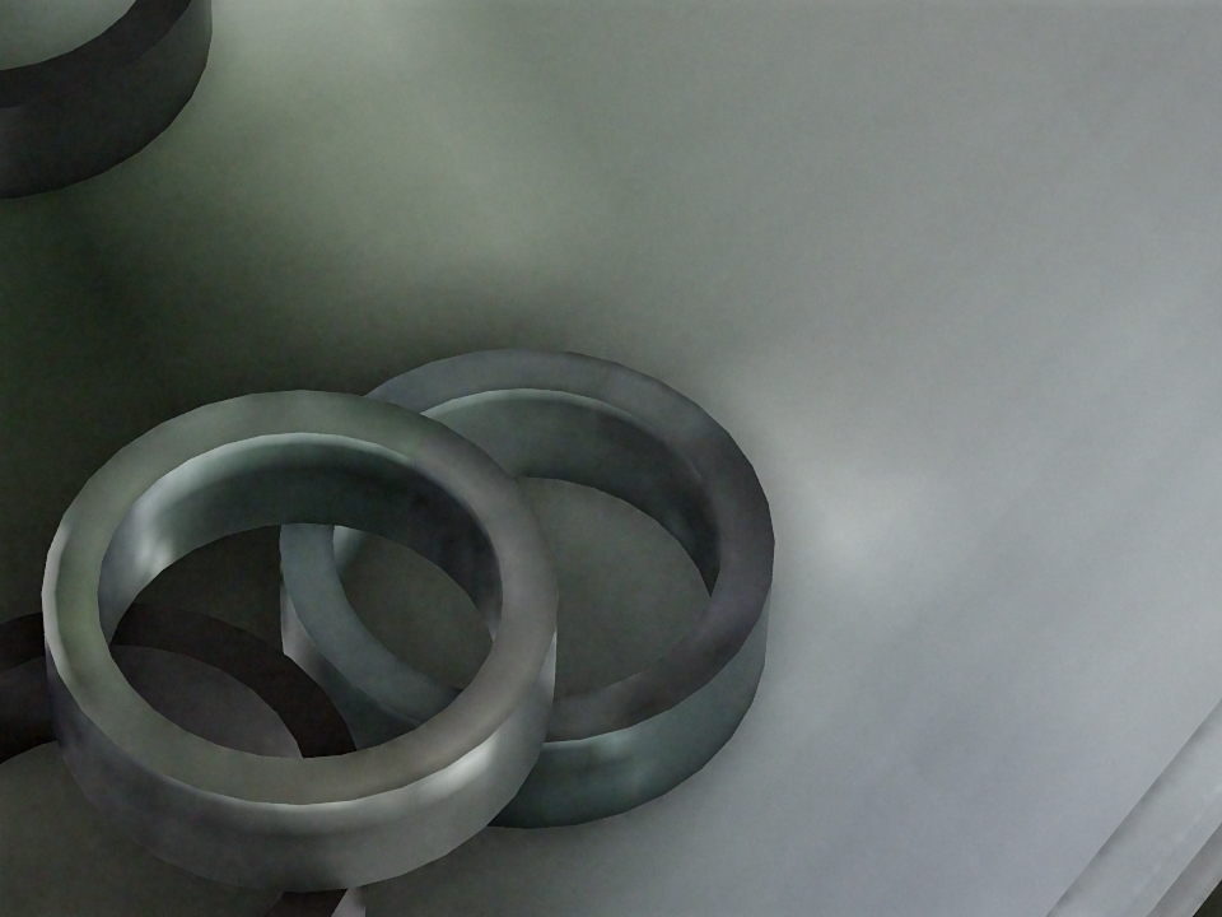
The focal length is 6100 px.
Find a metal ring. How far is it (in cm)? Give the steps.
Pixel: (135, 525)
Edge pixels: (46, 659), (557, 623)
Size in the image = √((557 - 46)² + (659 - 623)²) = 512 px
Physical size ≈ 5.2 cm
Depth = focal length × physical size / size in the image = 6100 × 5.2 / 512 = 62.0 cm
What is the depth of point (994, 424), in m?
0.682
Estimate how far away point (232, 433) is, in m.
0.635
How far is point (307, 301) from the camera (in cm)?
68.7
